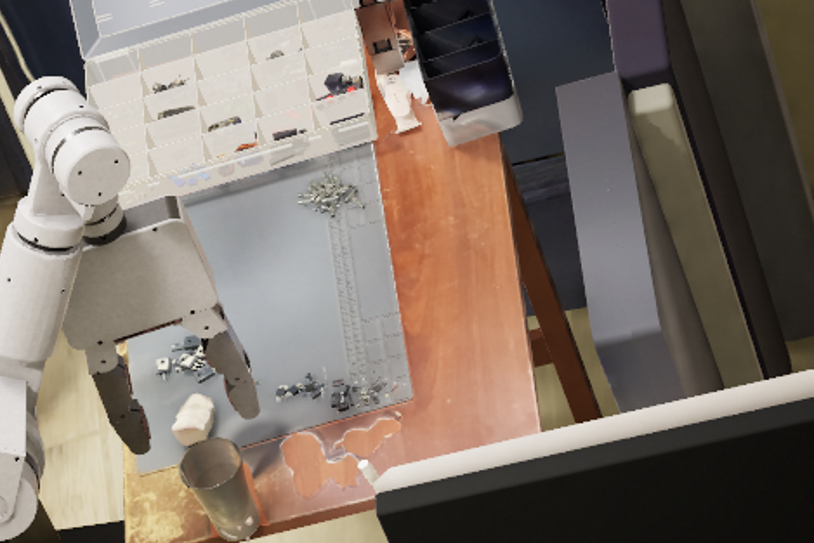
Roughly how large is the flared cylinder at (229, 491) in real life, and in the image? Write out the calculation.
Real size ≈ 11.2 cm
Edges: (196, 444), (256, 530)
Size in the image = √((256 − 196)² + (530 − 444)²) = 105 px
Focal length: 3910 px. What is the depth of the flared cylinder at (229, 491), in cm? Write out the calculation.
Depth = focal length × real size / size in the image = 3910 × 11.2 / 105 = 417.1 cm
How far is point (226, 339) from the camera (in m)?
3.855
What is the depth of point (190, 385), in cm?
422.5
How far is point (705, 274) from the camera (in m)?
4.390
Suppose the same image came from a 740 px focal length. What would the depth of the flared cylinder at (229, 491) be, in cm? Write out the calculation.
Depth = focal length × real size / size in the image = 740 × 11.2 / 105 = 78.9 cm
